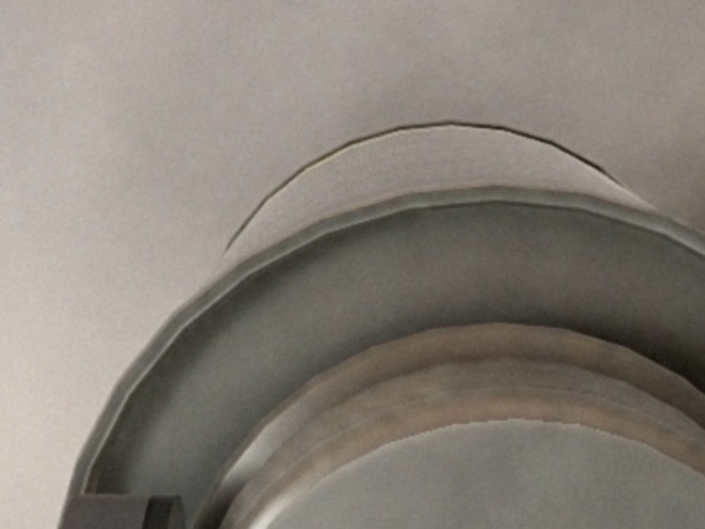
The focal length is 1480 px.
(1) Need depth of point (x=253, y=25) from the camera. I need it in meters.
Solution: Approx. 0.218 meters
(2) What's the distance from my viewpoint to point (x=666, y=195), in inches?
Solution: Approx. 8.7 inches
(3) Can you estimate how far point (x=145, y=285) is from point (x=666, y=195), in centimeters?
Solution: Approx. 8.0 centimeters
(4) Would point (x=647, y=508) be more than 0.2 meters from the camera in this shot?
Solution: Nope
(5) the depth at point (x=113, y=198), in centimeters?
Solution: Approx. 22.3 centimeters
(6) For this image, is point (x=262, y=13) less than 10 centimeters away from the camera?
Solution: Nope
